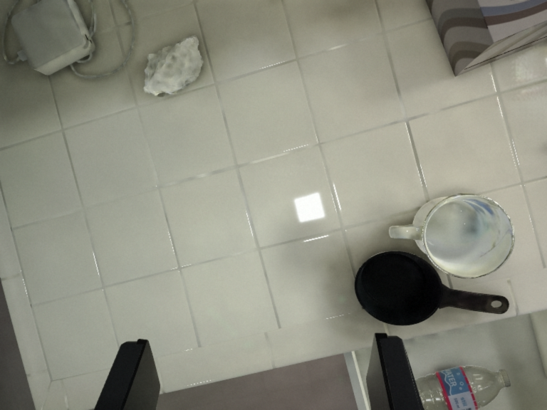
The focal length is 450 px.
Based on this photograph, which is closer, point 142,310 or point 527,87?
point 527,87

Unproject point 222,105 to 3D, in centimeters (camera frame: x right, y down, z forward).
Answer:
(-6.6, -12.9, 59.0)

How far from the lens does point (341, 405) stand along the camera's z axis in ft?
4.94

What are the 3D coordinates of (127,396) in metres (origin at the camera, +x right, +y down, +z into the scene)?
(-0.034, 0.044, 0.104)

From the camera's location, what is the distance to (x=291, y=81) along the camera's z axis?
1.894ft

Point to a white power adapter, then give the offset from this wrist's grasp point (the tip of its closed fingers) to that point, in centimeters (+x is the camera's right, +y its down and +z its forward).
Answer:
[47, 34], offset (-28.7, -25.7, 45.3)

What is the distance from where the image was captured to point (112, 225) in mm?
615

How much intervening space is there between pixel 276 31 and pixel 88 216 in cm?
35.0

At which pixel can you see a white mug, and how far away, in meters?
[483, 233], 0.525 meters

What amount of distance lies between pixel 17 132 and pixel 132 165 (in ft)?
0.57

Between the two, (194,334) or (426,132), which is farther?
(194,334)

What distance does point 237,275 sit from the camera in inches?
23.45

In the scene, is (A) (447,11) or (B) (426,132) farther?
(B) (426,132)

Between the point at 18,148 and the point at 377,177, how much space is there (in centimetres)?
48.8

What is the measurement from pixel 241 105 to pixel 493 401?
0.61 m

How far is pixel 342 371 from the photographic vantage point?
4.924ft

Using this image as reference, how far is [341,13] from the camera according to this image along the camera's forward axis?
56.7 centimetres

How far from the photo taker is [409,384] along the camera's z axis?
0.11m

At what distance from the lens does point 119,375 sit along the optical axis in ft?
0.35
